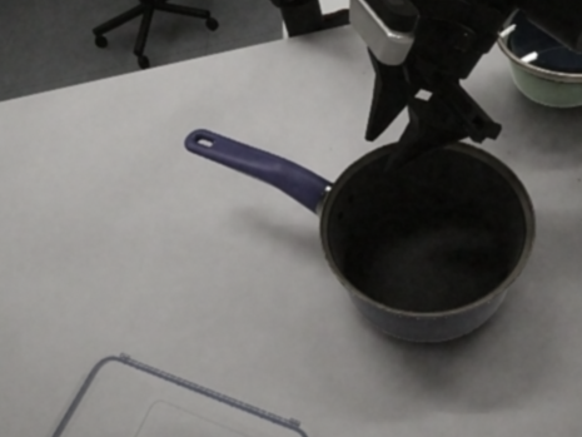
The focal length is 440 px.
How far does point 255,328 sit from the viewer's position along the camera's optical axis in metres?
0.44

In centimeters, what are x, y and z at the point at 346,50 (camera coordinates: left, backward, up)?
(-8.1, -63.7, 24.2)

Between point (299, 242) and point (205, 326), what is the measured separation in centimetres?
13.1

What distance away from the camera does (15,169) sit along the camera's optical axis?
67.7 cm

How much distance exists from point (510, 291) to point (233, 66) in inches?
19.98

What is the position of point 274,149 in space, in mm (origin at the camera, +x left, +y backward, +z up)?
(19, -566, 87)

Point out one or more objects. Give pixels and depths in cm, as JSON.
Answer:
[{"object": "saucepan", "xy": [464, 215], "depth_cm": 43.8}]

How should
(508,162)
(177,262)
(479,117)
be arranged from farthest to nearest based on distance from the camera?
(177,262), (508,162), (479,117)

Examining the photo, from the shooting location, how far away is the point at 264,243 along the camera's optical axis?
490mm

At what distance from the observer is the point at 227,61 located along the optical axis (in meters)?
0.69

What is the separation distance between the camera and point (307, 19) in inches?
26.16

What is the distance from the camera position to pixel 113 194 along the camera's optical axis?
0.60 metres

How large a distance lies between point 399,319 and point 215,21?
2.08 m

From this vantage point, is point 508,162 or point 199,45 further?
point 199,45

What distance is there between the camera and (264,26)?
207.1 cm

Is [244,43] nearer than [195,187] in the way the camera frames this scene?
No

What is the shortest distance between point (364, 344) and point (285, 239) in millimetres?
148

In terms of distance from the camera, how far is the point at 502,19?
302 mm
